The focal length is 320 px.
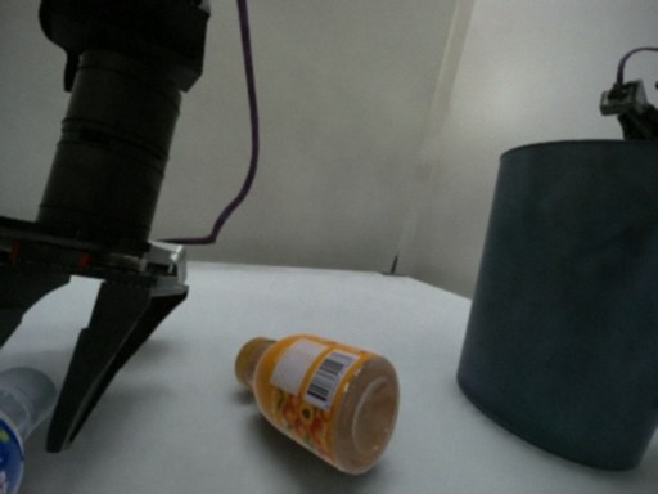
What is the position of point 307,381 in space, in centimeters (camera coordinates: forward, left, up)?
(18.7, 1.2, -7.7)

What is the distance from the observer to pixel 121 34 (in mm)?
191

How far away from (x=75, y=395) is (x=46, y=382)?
2.8cm

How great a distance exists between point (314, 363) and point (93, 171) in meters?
0.163

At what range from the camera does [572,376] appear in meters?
0.252

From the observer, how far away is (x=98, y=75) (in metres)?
0.181

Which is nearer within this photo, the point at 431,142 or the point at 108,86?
the point at 108,86

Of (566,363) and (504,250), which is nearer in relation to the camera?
(566,363)

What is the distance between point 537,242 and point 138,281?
28.8 cm

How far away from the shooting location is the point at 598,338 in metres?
0.243

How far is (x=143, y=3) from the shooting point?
18.7cm

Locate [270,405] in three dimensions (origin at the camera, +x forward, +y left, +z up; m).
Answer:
(0.201, 0.036, -0.098)

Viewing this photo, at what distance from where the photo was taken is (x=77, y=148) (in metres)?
0.176

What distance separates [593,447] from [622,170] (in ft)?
0.692

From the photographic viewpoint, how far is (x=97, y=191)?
0.176 metres

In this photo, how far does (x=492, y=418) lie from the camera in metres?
0.291

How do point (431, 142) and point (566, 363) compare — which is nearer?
point (566, 363)
